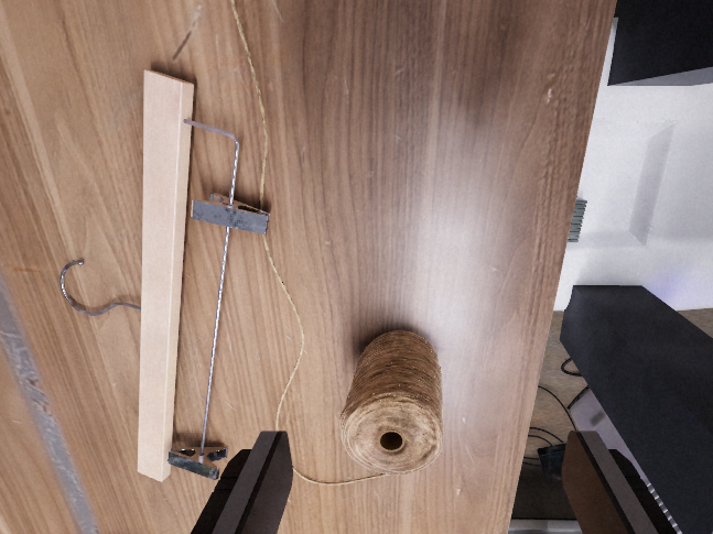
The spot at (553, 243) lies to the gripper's right.
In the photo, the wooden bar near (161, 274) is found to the left of the gripper.
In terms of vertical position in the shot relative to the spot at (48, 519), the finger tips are further up.
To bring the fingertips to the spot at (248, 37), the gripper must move 0.11 m left, 0.14 m up and 0.21 m forward.
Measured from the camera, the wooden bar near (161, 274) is 0.32 m away.
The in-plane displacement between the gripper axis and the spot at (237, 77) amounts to 0.12 m left and 0.12 m up.
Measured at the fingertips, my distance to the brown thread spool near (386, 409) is 0.13 m.
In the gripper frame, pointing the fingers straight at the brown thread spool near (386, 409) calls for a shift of 0.02 m left and 0.07 m down.
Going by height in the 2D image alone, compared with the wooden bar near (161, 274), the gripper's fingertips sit lower.
